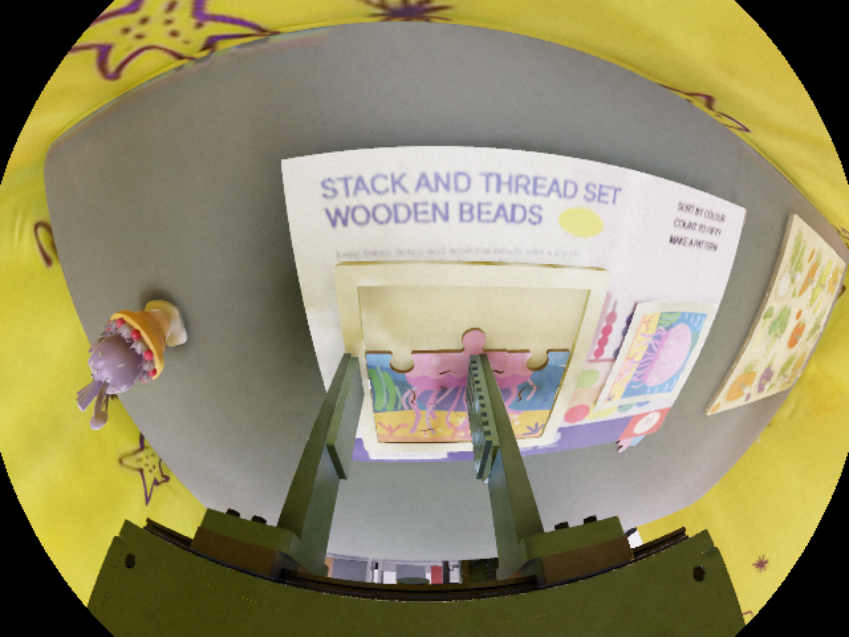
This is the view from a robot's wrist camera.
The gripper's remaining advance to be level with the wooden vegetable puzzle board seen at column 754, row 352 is 4 cm.
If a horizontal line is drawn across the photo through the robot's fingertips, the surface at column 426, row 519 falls below it.
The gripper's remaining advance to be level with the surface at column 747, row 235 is 4 cm.
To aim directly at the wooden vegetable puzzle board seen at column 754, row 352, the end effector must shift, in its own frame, down.
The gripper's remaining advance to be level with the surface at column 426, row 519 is 4 cm.
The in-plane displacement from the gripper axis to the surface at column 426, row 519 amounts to 1 cm right and 26 cm down.
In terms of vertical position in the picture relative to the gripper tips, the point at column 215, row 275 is further up.
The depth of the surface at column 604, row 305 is 12 cm.
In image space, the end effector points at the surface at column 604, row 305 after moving up.
